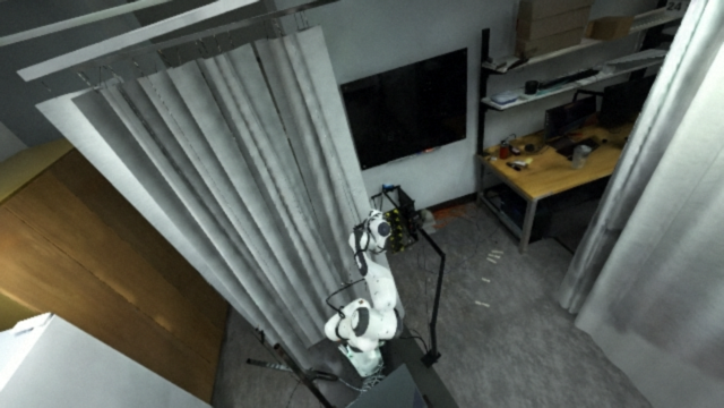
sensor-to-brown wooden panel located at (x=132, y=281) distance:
2.0 m
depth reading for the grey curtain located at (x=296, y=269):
1.9 m
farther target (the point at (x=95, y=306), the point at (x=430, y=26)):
the point at (x=430, y=26)
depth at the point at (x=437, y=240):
3.3 m
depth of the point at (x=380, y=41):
2.3 m
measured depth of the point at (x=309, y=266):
1.8 m
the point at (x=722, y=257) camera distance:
1.3 m
